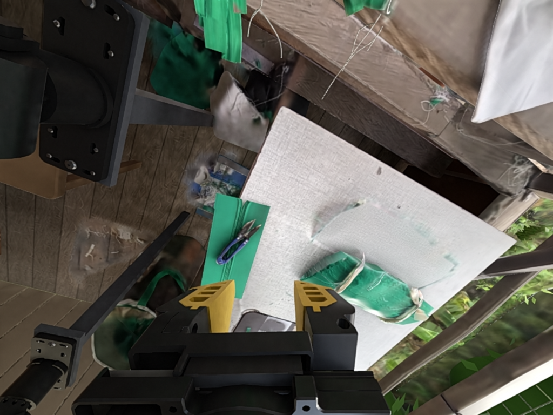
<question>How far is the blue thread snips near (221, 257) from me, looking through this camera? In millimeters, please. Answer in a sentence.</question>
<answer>In camera coordinates, the blue thread snips near (221, 257) has a depth of 315 mm.</answer>
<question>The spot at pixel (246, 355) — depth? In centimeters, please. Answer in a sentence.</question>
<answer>From where the picture was taken, the spot at pixel (246, 355) is about 6.5 cm away.</answer>
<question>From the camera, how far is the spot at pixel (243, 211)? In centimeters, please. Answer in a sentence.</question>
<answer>The camera is separated from the spot at pixel (243, 211) by 29.5 cm.</answer>
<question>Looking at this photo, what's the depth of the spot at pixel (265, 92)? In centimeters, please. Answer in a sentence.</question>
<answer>Looking through the camera, the spot at pixel (265, 92) is about 61.7 cm away.</answer>
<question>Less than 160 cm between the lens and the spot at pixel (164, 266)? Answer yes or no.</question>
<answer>Yes</answer>
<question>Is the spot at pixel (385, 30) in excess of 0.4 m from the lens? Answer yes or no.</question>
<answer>No</answer>
